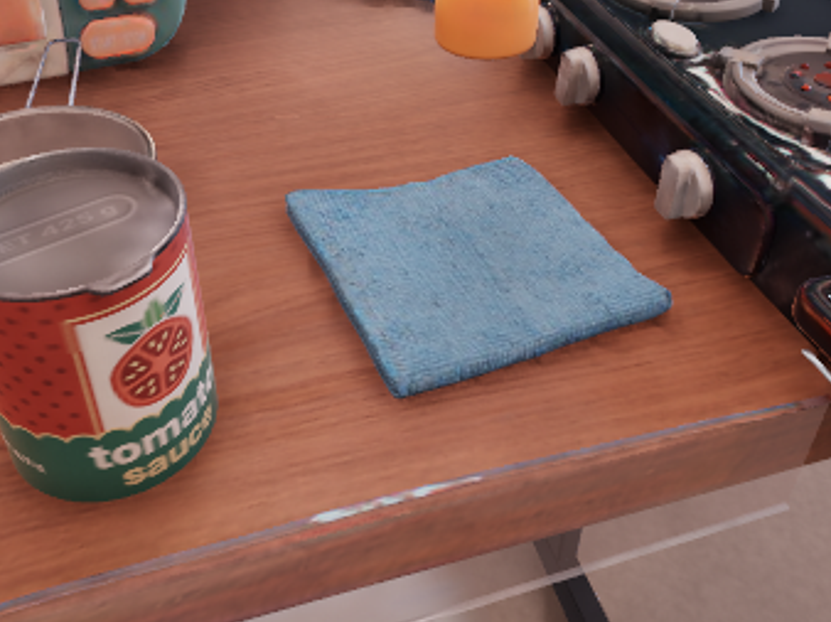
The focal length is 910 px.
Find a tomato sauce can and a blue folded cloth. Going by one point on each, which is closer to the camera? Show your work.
Tomato sauce can: pixel (156, 377), depth ≈ 24.7 cm
Blue folded cloth: pixel (470, 269), depth ≈ 33.4 cm
Compare the depths: 24.7 < 33.4
Answer: tomato sauce can
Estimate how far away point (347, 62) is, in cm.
48.4
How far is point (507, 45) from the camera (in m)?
0.323
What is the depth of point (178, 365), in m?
0.254
